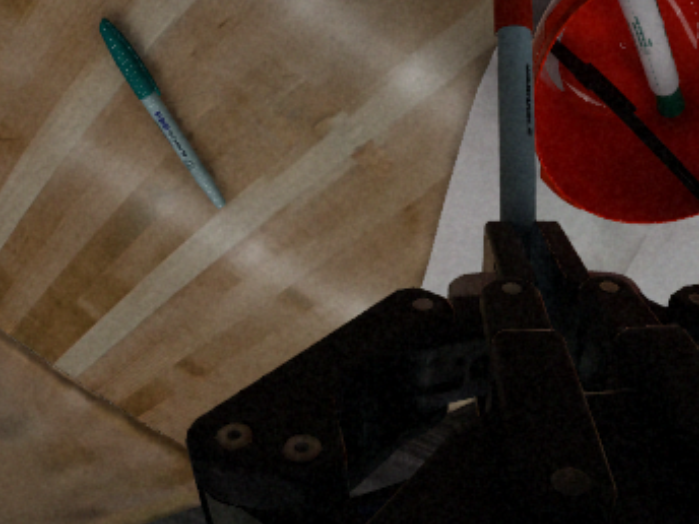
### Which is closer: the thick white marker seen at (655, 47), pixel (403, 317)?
Pixel (403, 317)

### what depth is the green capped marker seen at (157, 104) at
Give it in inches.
About 14.0 inches

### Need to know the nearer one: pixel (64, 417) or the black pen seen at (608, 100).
The black pen seen at (608, 100)

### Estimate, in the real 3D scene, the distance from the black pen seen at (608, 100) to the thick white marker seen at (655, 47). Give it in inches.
About 1.6 inches

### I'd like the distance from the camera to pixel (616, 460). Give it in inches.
About 3.1 inches

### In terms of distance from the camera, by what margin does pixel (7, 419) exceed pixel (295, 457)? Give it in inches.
About 23.2 inches

